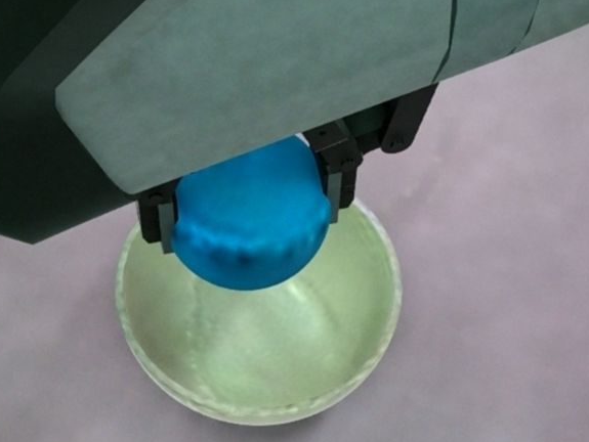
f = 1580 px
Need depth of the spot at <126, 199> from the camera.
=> 30.7 centimeters
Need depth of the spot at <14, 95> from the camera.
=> 24.9 centimeters
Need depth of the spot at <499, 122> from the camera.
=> 76.3 centimeters
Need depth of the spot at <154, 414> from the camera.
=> 68.1 centimeters
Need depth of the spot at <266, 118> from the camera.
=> 30.3 centimeters
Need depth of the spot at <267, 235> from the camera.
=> 56.6 centimeters
